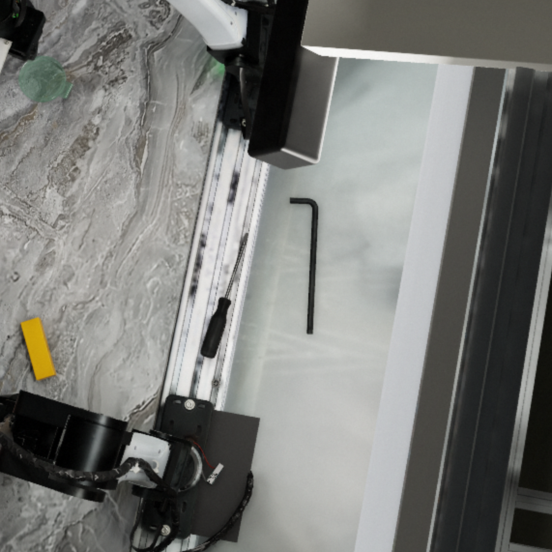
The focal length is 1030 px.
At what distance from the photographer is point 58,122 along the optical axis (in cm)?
157.4

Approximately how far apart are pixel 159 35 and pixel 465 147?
1.057 meters

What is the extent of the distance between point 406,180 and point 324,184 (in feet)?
0.400

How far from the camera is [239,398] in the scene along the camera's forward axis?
4.893 feet

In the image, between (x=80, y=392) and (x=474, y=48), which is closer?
(x=474, y=48)

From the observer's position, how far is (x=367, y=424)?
1480mm

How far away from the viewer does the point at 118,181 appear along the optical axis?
155.6 cm

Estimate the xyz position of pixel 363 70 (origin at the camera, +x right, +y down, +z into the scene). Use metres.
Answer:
(0.131, -0.309, 1.570)

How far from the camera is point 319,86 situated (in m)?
0.614

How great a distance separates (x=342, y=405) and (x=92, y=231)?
0.452 m

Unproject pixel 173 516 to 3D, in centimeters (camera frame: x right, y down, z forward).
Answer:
(-13.1, 30.7, 130.5)

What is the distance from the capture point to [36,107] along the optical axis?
157.9cm

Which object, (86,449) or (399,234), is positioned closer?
(86,449)

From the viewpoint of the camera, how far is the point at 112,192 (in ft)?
5.095

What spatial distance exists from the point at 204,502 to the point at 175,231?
399mm

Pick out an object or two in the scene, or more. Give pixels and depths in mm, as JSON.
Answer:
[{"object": "black screwdriver", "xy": [216, 322], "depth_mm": 1490}]

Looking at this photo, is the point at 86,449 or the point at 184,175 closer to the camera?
the point at 86,449

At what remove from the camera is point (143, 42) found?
1591 millimetres
